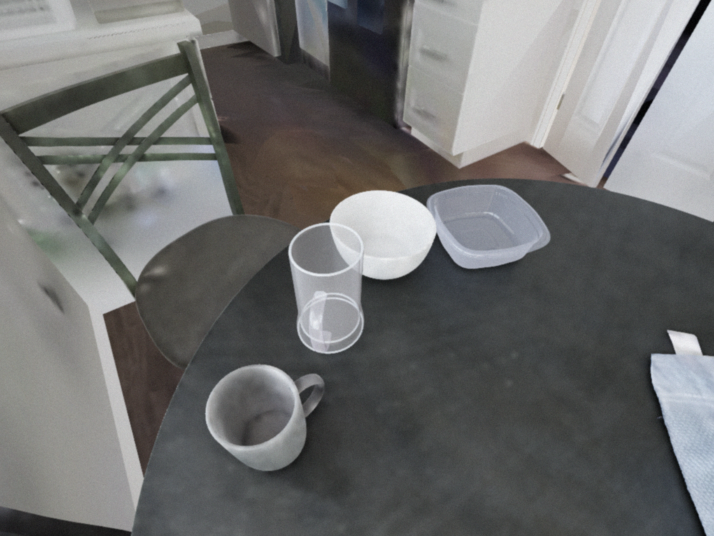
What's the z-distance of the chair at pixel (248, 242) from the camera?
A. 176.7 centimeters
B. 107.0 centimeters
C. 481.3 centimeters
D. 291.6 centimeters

B. 107.0 centimeters

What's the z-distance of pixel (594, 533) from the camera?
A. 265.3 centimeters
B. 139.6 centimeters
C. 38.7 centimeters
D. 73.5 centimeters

C. 38.7 centimeters

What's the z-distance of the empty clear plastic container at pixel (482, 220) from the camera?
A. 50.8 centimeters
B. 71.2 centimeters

B. 71.2 centimeters

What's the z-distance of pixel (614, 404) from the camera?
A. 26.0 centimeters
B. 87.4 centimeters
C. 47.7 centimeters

C. 47.7 centimeters

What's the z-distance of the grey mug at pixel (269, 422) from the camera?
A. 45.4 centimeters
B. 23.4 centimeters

A. 45.4 centimeters

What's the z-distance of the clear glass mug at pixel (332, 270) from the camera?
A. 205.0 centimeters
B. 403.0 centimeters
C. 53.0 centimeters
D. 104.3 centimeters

C. 53.0 centimeters

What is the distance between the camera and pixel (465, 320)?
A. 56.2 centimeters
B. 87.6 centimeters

A. 56.2 centimeters

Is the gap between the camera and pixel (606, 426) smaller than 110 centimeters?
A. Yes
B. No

A. Yes

